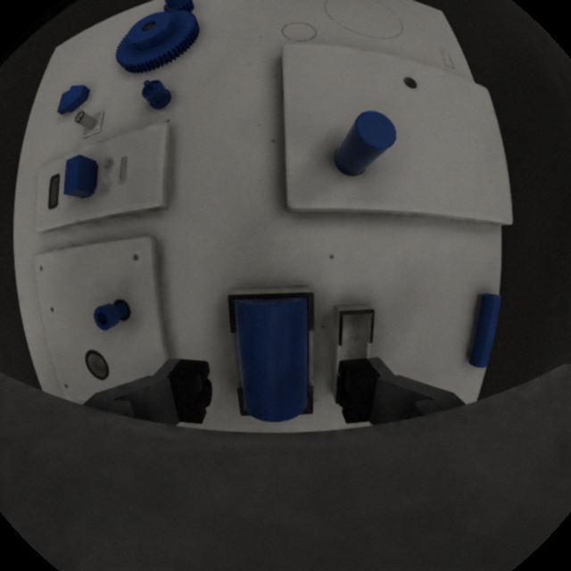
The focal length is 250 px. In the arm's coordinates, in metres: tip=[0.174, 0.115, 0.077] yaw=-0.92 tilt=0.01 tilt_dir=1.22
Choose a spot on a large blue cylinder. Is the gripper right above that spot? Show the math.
Large blue cylinder: pixel (276, 333)
Spot straight below the gripper: (274, 362)
Error right in the image ≈ 0.000 m
Error up in the image ≈ 0.014 m
Image right, in the arm's axes = (cos(yaw), sin(yaw)) = (cos(-0.92), sin(-0.92)) = (0.606, -0.796)
Image up, in the arm's axes = (-sin(yaw), cos(yaw)) = (0.796, 0.606)
Move = error right × image right + error up × image up = 0.000 × (0.606, -0.796) + 0.014 × (0.796, 0.606) = (0.011, 0.008) m
New position = tip + move = (0.174, 0.115) + (0.011, 0.008) = (0.185, 0.123) m
Length of the move = √(0.011² + 0.008²) = 0.014 m
Lined up (within 0.02 m)? 0.014 < 0.02, so yes
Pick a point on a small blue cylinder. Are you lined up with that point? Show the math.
Small blue cylinder: pixel (110, 313)
Spot straight below the gripper: (274, 362)
Error right in the image ≈ -0.082 m
Error up in the image ≈ 0.019 m
Image right, in the arm's axes = (cos(yaw), sin(yaw)) = (cos(-0.92), sin(-0.92)) = (0.606, -0.796)
Image up, in the arm's axes = (-sin(yaw), cos(yaw)) = (0.796, 0.606)
Move = error right × image right + error up × image up = -0.082 × (0.606, -0.796) + 0.019 × (0.796, 0.606) = (-0.035, 0.077) m
New position = tip + move = (0.174, 0.115) + (-0.035, 0.077) = (0.139, 0.192) m
Length of the move = √((-0.035)² + 0.077²) = 0.085 m
Lined up (within 0.02 m)? 0.085 ≥ 0.02, so no
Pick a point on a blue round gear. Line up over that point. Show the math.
Blue round gear: pixel (177, 30)
Spot straight below the gripper: (274, 362)
Error right in the image ≈ -0.067 m
Error up in the image ≈ 0.202 m
Image right, in the arm's axes = (cos(yaw), sin(yaw)) = (cos(-0.92), sin(-0.92)) = (0.606, -0.796)
Image up, in the arm's axes = (-sin(yaw), cos(yaw)) = (0.796, 0.606)
Move = error right × image right + error up × image up = -0.067 × (0.606, -0.796) + 0.202 × (0.796, 0.606) = (0.120, 0.176) m
New position = tip + move = (0.174, 0.115) + (0.120, 0.176) = (0.294, 0.291) m
Length of the move = √(0.120² + 0.176²) = 0.213 m
Lined up to begin with (within 0.02 m)? 0.213 ≥ 0.02, so no
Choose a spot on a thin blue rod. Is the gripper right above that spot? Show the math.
Thin blue rod: pixel (481, 341)
Spot straight below the gripper: (274, 362)
Error right in the image ≈ 0.135 m
Error up in the image ≈ -0.008 m, after correcting for the viewing angle (in raw pixels, the point is above the landing spot)
Image right, in the arm's axes = (cos(yaw), sin(yaw)) = (cos(-0.92), sin(-0.92)) = (0.606, -0.796)
Image up, in the arm's axes = (-sin(yaw), cos(yaw)) = (0.796, 0.606)
Move = error right × image right + error up × image up = 0.135 × (0.606, -0.796) + (-0.008) × (0.796, 0.606) = (0.075, -0.112) m
New position = tip + move = (0.174, 0.115) + (0.075, -0.112) = (0.249, 0.003) m
Length of the move = √(0.075² + (-0.112)²) = 0.135 m
Lined up (within 0.02 m)? 0.135 ≥ 0.02, so no
